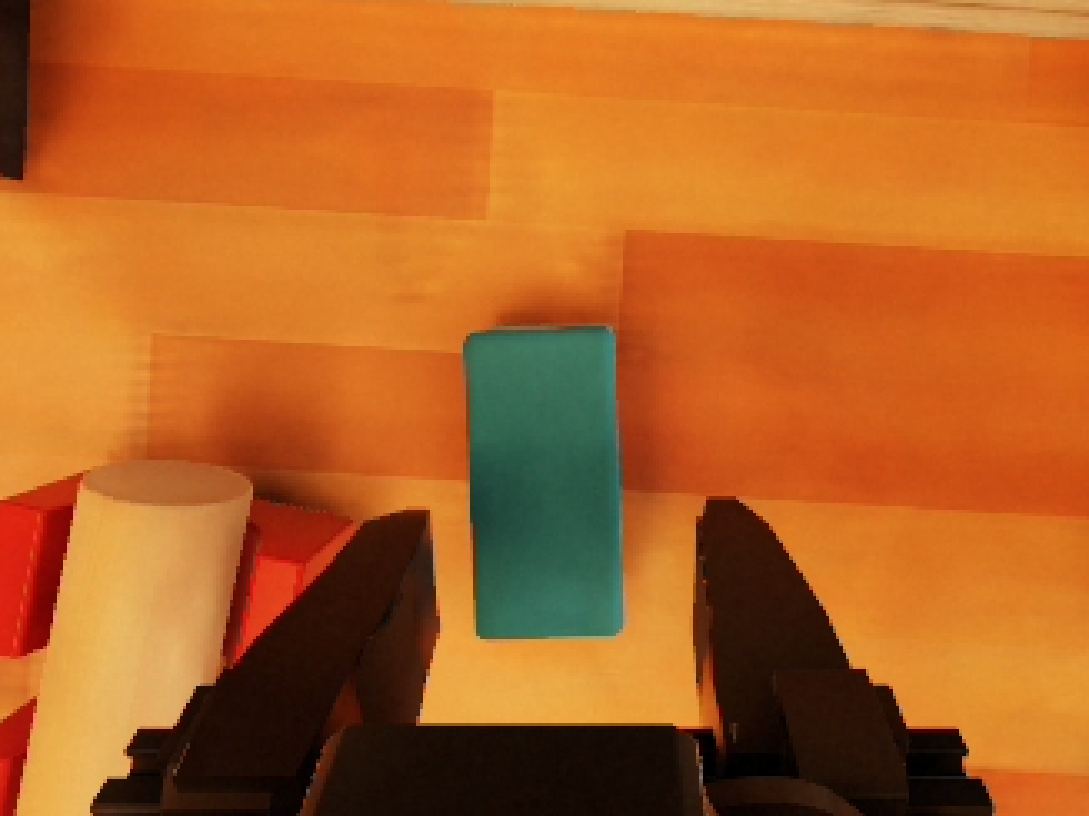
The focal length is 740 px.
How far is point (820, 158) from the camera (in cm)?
16.9
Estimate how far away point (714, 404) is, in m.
0.170
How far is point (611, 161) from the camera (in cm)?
16.9
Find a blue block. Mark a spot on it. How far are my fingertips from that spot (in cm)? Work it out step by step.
Where the fingertips would meet: at (561, 544), depth ≈ 12.7 cm
Blue block: at (557, 517), depth ≈ 14.2 cm
Ahead = object depth - fingertip depth = 14.2 - 12.7 = 1.5 cm
Right of the fingertips ≈ -0.2 cm
Down from the fingertips ≈ 0.0 cm
Straight-line distance = √(ahead² + right² + down²) = √(1.5² + (-0.2)² + 0.0²) = 1.5 cm
